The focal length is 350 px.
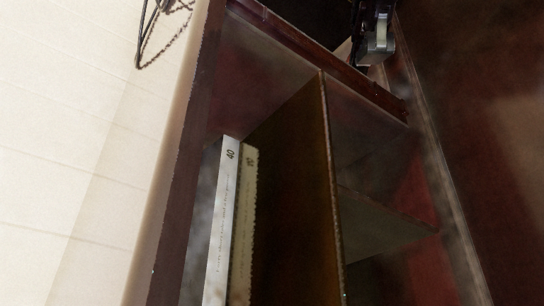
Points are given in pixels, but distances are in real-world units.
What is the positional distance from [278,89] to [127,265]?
223mm

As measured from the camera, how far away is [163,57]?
10.69 inches

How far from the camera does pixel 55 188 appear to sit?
40.0 cm

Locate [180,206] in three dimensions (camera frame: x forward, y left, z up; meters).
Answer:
(0.154, 0.040, -0.024)

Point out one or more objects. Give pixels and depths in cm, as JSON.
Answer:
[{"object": "black cable", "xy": [138, 50], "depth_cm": 39.2}]

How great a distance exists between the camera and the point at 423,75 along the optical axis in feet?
1.27

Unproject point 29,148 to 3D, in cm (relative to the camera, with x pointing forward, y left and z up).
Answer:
(40.4, 28.0, 0.5)

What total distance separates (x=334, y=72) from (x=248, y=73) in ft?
0.26

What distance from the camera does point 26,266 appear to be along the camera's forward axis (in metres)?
0.35

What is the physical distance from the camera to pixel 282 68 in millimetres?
304

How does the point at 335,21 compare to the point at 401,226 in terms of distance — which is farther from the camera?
the point at 335,21

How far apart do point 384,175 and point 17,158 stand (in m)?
0.41

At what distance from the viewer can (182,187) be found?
0.16 meters

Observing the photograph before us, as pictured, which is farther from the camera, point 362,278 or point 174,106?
point 362,278

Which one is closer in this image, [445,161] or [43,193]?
[445,161]

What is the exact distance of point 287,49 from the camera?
292 millimetres

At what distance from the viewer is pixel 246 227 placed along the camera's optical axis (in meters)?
0.31

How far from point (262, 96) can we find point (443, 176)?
0.598 ft
